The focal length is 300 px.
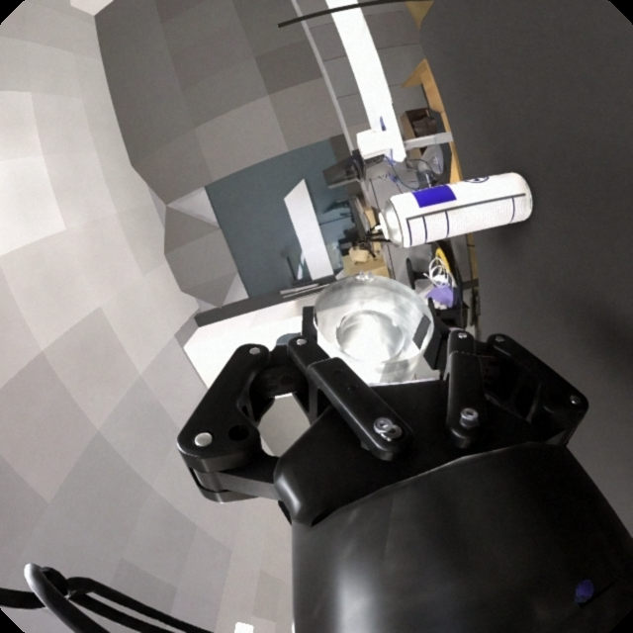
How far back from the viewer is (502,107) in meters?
0.23

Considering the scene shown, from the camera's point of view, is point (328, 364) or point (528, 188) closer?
point (328, 364)

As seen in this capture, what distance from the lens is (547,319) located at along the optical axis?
292 mm

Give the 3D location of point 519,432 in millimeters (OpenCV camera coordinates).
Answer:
(61, 35, 70)

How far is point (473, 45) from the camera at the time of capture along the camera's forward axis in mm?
211

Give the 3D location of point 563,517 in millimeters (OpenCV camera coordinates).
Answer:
(34, 28, 24)

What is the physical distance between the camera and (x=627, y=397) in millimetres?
153

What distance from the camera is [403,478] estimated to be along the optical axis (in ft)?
0.21

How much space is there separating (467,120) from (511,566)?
18.82 inches

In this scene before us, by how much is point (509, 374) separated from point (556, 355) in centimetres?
26.8

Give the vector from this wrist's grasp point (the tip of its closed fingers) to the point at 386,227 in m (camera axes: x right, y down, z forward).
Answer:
(0.047, -0.094, 0.128)

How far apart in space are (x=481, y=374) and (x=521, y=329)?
379 millimetres

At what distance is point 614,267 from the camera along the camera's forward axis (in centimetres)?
15.5

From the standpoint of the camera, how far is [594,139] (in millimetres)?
128

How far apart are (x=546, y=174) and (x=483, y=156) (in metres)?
0.14

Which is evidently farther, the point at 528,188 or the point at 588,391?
the point at 528,188

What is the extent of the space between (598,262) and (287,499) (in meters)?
0.30

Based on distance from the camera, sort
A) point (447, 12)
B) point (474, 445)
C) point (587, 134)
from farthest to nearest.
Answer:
point (447, 12) > point (587, 134) > point (474, 445)

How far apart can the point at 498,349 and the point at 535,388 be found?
0.03 m

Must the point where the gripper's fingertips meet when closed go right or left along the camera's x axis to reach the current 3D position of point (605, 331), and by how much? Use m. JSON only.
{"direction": "right", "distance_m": 0.241}

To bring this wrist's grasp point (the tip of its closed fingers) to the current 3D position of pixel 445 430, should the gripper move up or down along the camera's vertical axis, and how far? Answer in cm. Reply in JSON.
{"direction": "down", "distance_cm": 3.2}

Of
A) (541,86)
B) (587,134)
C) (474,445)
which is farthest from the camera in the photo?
(541,86)

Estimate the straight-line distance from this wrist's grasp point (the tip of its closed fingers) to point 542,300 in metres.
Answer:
0.28

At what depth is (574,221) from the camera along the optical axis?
0.20m

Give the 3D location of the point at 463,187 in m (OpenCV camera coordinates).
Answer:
(0.157, -0.138, 0.270)

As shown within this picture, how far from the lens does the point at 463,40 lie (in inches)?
8.66

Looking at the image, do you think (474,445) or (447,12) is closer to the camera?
(474,445)
